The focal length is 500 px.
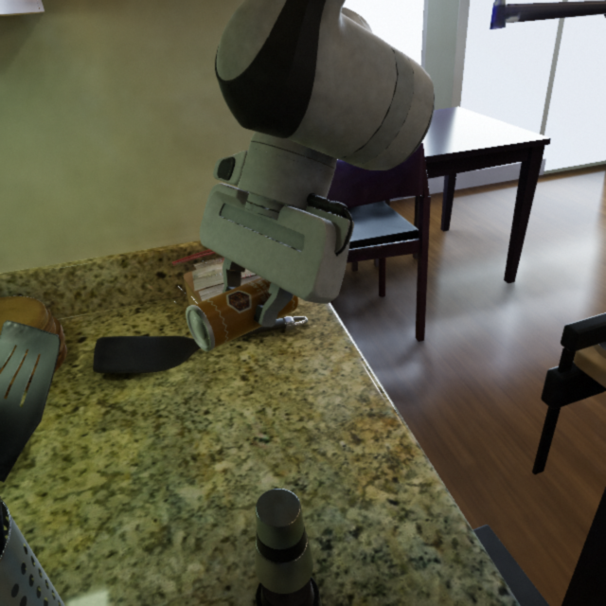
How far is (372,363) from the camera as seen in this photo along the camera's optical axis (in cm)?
216.6

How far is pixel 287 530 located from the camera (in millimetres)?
364

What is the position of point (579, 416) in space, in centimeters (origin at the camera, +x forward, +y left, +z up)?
(182.4, -100.4, -41.2)

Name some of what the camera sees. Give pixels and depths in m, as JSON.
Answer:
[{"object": "slotted turner", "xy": [10, 438], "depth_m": 0.352}, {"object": "brown spice canister", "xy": [225, 324], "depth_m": 0.488}, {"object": "black spatula", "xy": [127, 358], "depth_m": 0.770}]

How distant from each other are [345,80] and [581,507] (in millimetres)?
1617

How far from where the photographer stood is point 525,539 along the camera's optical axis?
4.727ft

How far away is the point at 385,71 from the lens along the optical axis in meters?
0.36

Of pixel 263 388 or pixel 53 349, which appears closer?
pixel 53 349

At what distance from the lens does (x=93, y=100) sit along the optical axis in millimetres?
770

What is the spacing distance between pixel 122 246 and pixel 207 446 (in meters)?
0.44

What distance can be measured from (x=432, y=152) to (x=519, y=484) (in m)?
1.35

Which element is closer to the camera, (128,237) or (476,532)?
(128,237)

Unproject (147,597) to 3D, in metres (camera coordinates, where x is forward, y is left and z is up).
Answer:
(0.472, 0.146, -0.276)

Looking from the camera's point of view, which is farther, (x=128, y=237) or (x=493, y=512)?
(x=493, y=512)

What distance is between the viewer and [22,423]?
13.94 inches

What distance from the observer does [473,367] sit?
6.864ft

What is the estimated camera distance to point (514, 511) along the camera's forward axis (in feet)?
4.98

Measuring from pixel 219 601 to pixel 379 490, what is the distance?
0.20 m
